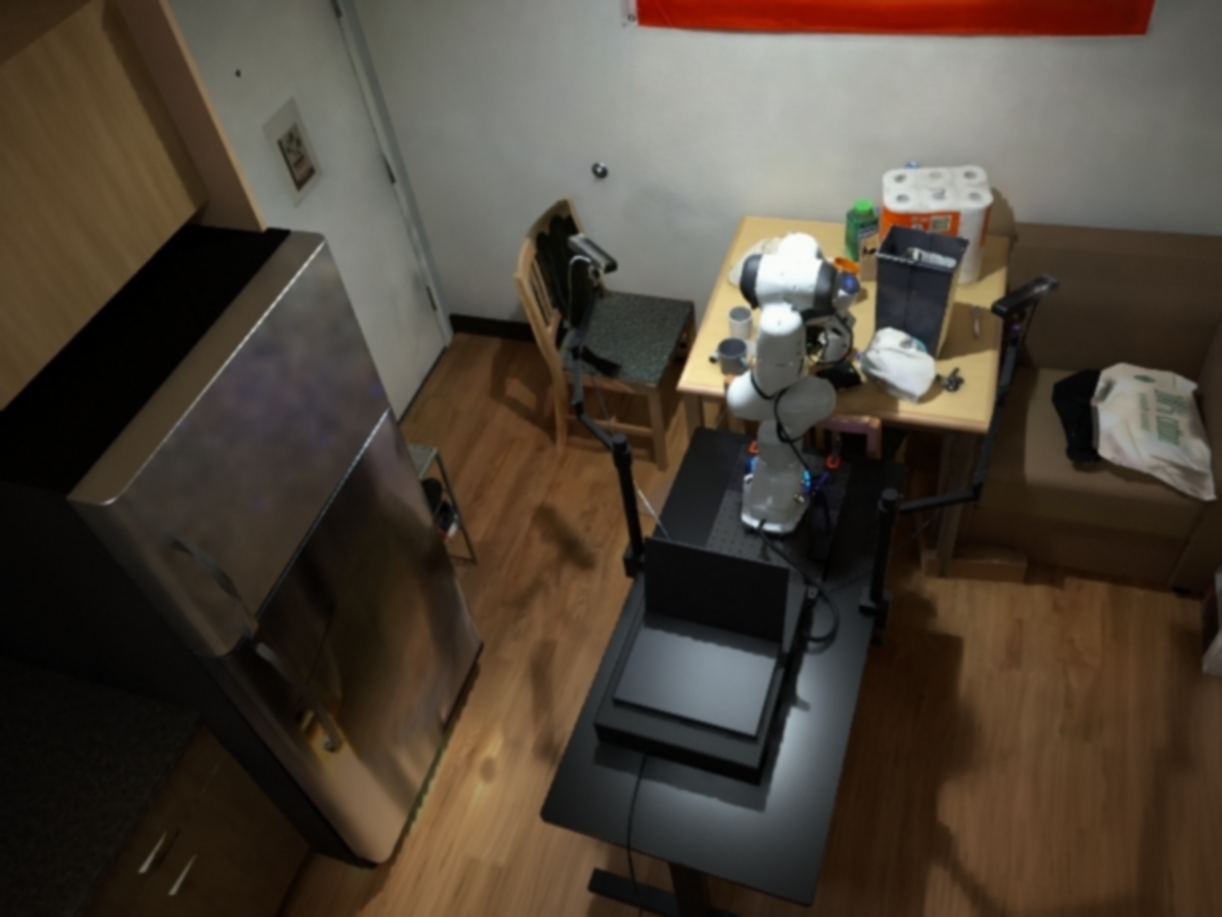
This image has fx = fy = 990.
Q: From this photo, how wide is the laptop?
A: 0.33 m
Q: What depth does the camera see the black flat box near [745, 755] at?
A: 2.08 m
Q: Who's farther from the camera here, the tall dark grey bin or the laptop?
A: The tall dark grey bin
